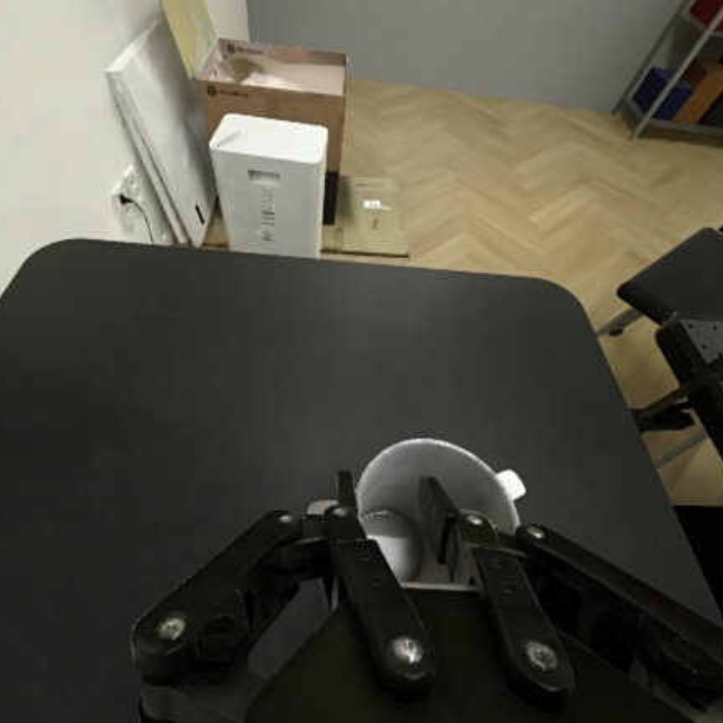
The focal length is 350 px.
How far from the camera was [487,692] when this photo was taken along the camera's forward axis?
0.187 ft

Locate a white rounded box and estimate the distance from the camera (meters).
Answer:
(283,166), 1.152 meters

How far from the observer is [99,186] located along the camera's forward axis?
1.11 metres

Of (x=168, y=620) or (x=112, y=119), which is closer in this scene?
(x=168, y=620)

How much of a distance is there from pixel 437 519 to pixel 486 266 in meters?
1.83

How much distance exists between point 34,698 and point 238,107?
1.71 meters

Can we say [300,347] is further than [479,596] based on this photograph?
Yes

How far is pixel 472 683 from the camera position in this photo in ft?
0.19

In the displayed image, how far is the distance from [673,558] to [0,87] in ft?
4.52

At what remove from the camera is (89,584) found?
0.690 feet

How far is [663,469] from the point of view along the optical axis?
1.26m

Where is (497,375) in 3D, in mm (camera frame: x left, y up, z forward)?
(-145, -26, 402)

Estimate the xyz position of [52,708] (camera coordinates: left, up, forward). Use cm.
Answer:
(19.9, -22.4, 16.6)

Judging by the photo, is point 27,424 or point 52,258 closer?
point 27,424

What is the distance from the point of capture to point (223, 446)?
29.6cm

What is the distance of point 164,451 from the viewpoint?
28.3cm

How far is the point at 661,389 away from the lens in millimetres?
1503

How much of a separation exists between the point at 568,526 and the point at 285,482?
10.00 inches
